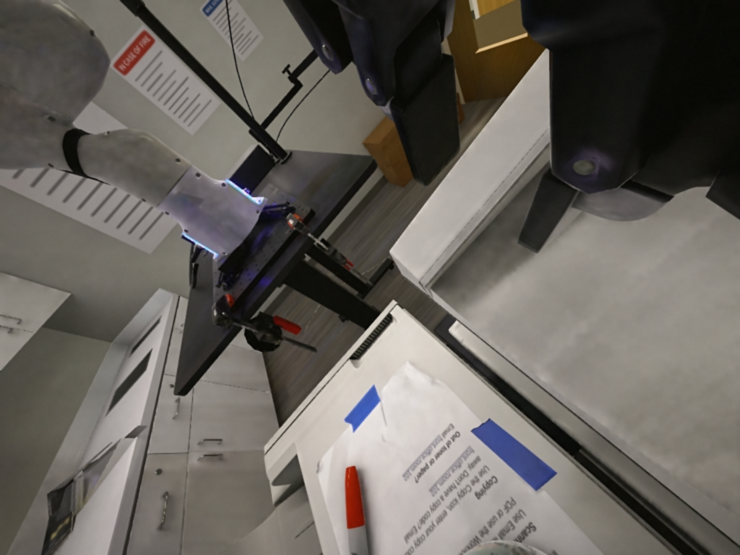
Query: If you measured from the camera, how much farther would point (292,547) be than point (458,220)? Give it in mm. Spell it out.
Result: two hundred twenty-four millimetres
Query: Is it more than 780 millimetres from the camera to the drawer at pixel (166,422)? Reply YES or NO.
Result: YES
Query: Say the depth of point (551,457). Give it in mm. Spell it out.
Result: two hundred two millimetres
